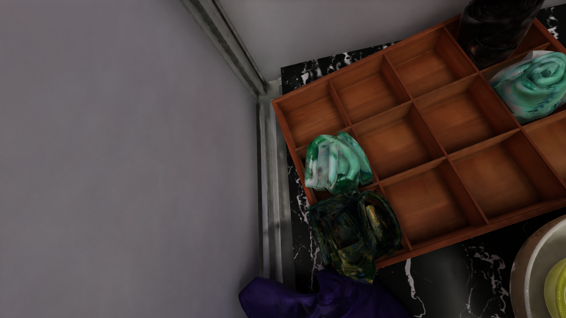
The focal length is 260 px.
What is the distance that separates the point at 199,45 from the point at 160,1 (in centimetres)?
6.9

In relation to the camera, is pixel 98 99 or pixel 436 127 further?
pixel 436 127

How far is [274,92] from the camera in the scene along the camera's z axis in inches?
18.94

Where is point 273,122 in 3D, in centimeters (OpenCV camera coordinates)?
(-1.6, -6.5, 45.9)

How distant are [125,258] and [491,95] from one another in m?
0.416

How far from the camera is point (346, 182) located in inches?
12.67

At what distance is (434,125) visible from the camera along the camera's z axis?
1.174 feet

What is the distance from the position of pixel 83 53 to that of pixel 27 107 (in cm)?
5.4

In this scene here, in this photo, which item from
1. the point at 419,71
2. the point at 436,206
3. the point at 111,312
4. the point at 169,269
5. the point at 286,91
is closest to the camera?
the point at 111,312

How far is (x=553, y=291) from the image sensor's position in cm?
24.0

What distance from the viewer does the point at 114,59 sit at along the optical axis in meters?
0.192

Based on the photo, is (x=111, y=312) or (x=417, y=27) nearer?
(x=111, y=312)

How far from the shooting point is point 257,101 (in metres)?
0.502

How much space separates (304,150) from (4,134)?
294 millimetres

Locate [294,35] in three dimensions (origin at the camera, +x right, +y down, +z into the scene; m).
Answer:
(0.018, -0.188, 0.388)

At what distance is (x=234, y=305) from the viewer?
32.5 cm

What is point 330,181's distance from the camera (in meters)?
0.306
